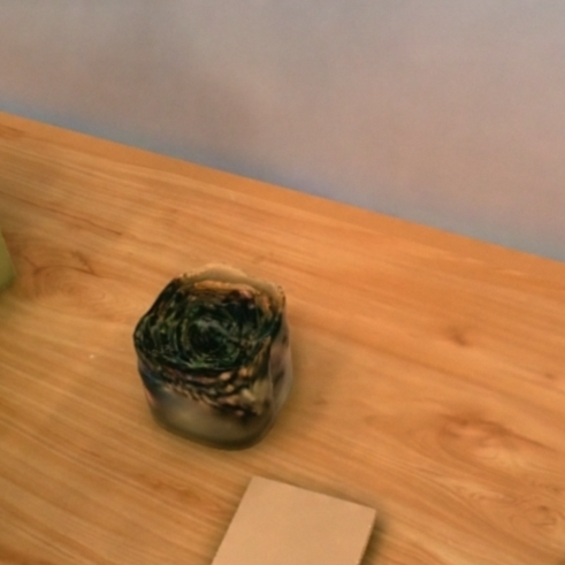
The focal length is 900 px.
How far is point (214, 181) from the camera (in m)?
0.69
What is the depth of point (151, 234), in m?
0.65
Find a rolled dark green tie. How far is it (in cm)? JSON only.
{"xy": [221, 382], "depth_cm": 46.2}
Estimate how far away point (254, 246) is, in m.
0.63
